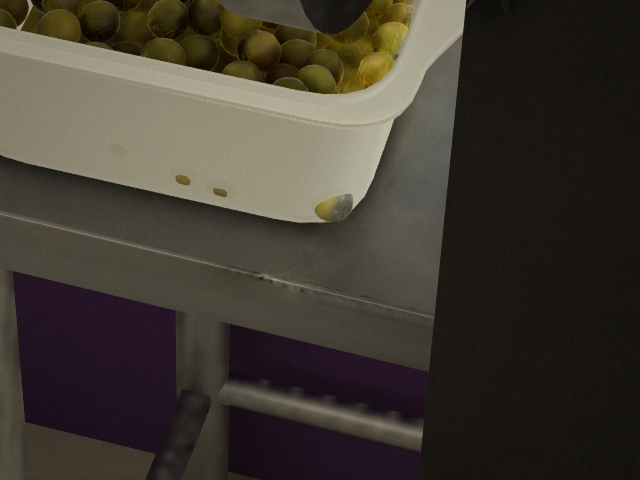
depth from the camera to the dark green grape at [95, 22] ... 1152mm
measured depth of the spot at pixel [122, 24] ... 1201mm
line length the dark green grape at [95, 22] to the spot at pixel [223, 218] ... 104mm
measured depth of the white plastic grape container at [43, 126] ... 1116mm
